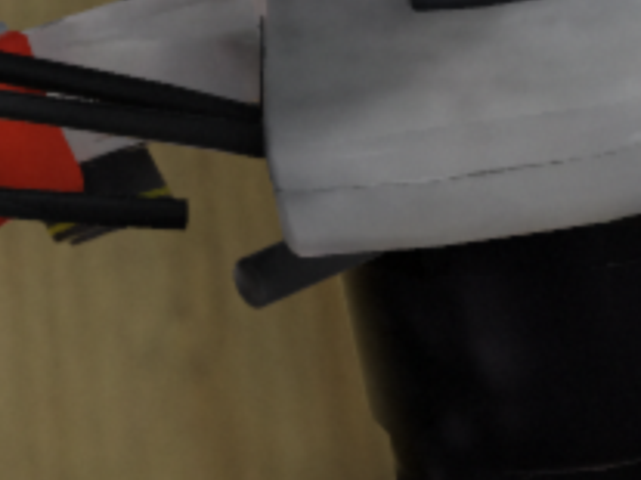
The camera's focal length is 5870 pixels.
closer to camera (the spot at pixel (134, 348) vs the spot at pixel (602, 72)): The spot at pixel (602, 72)
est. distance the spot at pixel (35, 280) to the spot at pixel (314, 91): 23.9 cm
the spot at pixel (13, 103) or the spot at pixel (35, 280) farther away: The spot at pixel (35, 280)
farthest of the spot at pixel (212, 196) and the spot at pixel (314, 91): The spot at pixel (212, 196)
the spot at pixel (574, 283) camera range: 86.8 cm
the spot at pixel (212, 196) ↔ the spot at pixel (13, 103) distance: 26.3 cm
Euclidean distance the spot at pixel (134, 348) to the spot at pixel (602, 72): 25.5 cm
